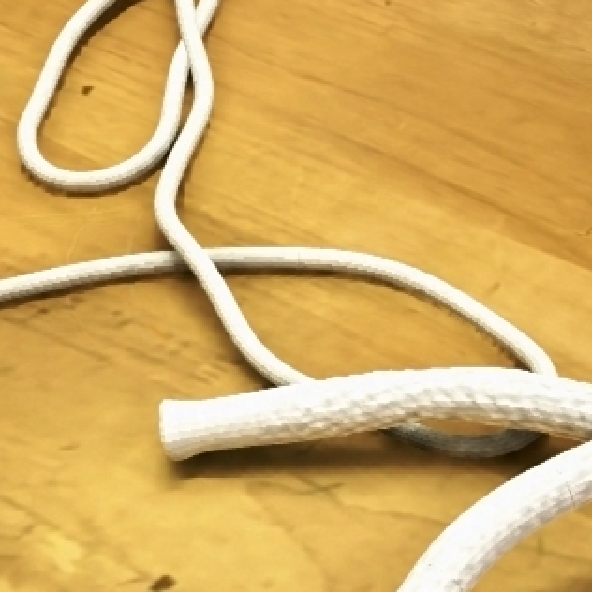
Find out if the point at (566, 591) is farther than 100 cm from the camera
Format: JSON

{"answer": false}

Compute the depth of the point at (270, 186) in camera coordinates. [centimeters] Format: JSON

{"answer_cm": 78.2}

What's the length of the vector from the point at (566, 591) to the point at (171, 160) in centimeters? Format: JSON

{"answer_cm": 19.8}

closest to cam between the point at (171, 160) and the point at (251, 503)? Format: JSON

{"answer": "point at (251, 503)"}

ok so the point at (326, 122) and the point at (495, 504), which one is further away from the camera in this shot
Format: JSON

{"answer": "point at (326, 122)"}

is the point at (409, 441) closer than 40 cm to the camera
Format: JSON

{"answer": false}

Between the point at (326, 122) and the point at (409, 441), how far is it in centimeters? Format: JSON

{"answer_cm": 14.3}

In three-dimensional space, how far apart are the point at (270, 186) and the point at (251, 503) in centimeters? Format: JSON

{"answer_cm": 12.9}

